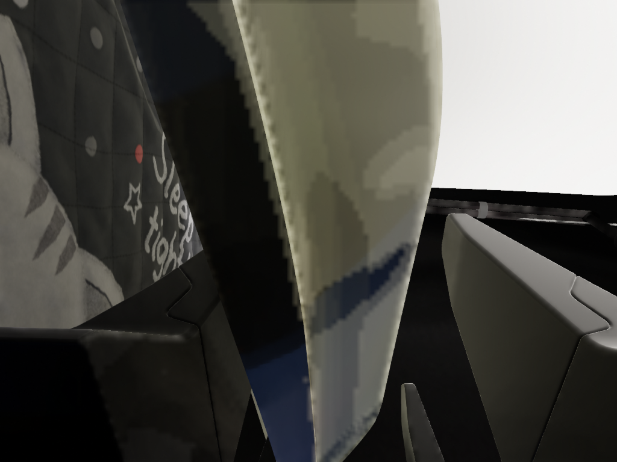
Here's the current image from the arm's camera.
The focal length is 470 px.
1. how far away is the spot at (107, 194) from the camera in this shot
22.1 centimetres
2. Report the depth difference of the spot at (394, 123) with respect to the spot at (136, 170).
-17.7 centimetres
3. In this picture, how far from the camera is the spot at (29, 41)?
16.5 centimetres
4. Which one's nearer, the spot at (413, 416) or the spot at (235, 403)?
the spot at (235, 403)
